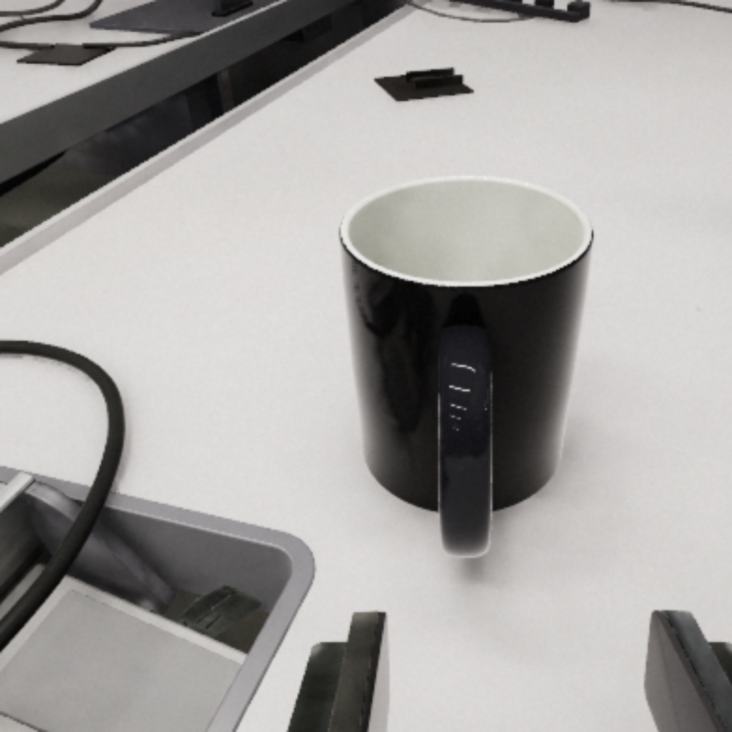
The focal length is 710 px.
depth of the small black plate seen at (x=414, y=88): 68 centimeters
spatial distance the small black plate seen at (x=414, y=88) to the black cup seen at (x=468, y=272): 46 centimeters
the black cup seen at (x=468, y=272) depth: 28 centimeters
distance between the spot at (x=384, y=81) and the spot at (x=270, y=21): 32 centimeters
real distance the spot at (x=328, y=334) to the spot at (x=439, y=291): 16 centimeters
